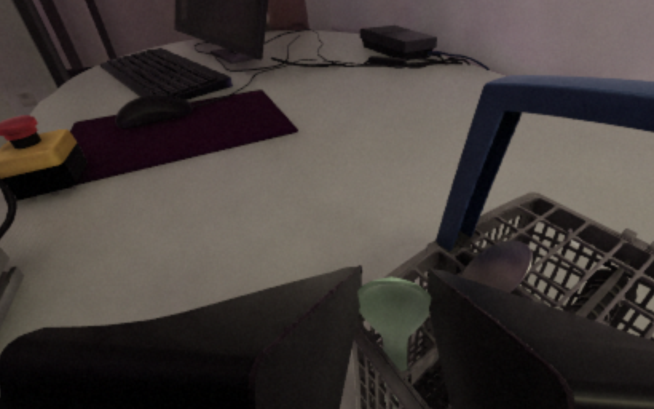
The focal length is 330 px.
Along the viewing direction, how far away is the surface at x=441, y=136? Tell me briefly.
Somewhere near 0.513 meters.
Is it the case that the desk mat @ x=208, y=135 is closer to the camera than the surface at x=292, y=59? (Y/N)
Y
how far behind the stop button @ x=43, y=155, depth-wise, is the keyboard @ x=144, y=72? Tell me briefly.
The keyboard @ x=144, y=72 sits 0.405 meters further back.
